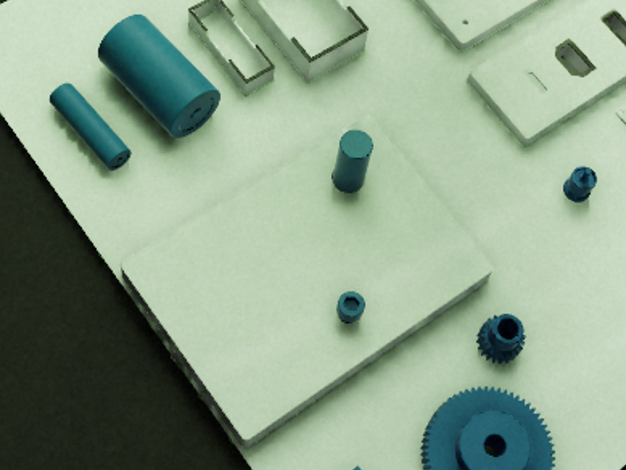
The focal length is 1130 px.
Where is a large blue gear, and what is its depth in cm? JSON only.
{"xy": [449, 451], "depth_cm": 52.3}
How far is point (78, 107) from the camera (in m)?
0.564
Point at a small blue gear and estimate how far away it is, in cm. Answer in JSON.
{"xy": [494, 325], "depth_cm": 53.9}
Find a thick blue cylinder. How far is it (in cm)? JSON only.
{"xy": [124, 57], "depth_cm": 56.2}
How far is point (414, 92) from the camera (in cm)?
61.0
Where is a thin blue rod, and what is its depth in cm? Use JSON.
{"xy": [73, 115], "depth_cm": 56.3}
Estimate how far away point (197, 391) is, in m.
0.530
